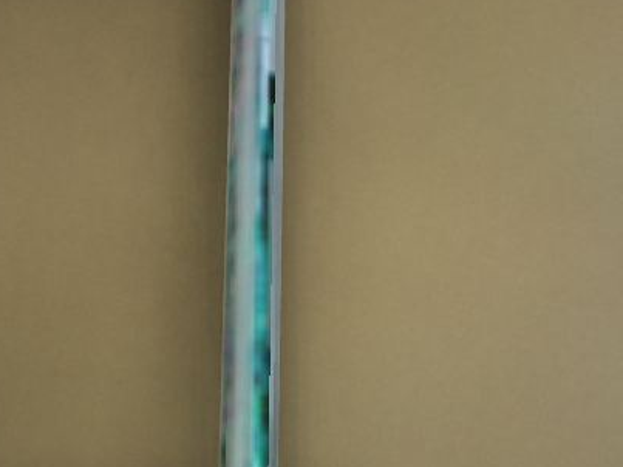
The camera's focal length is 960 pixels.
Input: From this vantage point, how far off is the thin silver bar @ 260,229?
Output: 0.106 meters
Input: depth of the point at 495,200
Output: 0.125 meters
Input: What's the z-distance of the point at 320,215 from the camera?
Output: 0.123 meters
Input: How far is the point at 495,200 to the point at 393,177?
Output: 0.013 meters
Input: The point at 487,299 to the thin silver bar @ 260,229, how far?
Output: 0.034 meters
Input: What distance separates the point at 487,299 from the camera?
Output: 0.123 meters
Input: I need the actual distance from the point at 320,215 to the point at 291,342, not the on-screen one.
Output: 0.016 meters
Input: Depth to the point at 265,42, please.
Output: 0.111 meters
